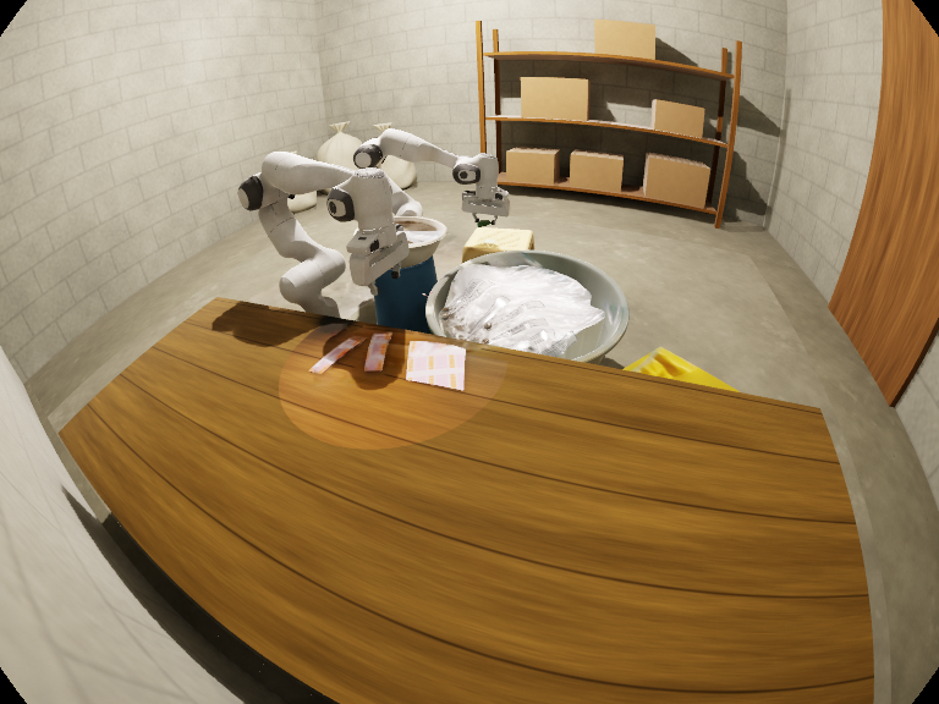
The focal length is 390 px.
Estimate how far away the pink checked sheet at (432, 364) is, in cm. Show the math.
Physical size ≈ 12.2 cm
Edges: (407, 360), (464, 369)
Apparent size = √((464 − 407)² + (369 − 360)²) = 58 px
Distance from the camera = focal length × physical size / apparent size = 390 × 12.2 / 58 = 82.0 cm
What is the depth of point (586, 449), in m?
0.602
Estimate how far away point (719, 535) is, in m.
0.444
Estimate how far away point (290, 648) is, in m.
0.351
